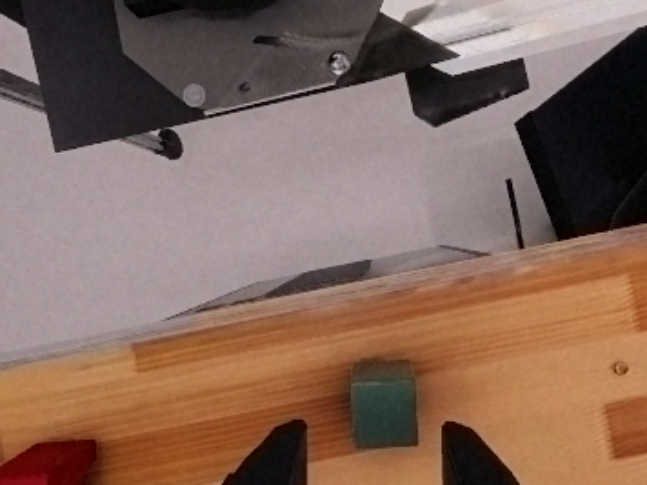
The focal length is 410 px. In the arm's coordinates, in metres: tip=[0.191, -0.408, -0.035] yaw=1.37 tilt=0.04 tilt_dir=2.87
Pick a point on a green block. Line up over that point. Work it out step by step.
Green block: pixel (378, 402)
Where the gripper would land: (375, 418)
Offset right in the picture ≈ 0.002 m
Offset up in the picture ≈ 0.007 m
Picture right, in the arm's axes = (cos(yaw), sin(yaw)) = (cos(1.37), sin(1.37)) = (0.199, 0.980)
Picture up, in the arm's axes = (-sin(yaw), cos(yaw)) = (-0.980, 0.199)
Move = offset right * picture right + offset up * picture up = 0.002 * (0.199, 0.980) + 0.007 * (-0.980, 0.199) = (-0.006, 0.003) m
Target = tip + move = (0.191, -0.408) + (-0.006, 0.003) = (0.185, -0.405) m
Distance to move = sqrt((-0.006)^2 + 0.003^2) = 0.007 m
Lined up already (within 0.02 m)? 0.007 < 0.02, so yes
